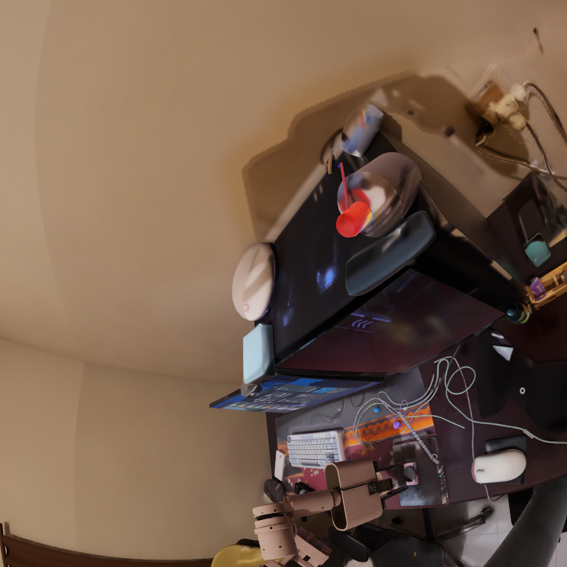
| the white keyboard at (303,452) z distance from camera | 88.8 cm |
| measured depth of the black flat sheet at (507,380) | 40.4 cm |
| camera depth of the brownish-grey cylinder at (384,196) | 21.0 cm |
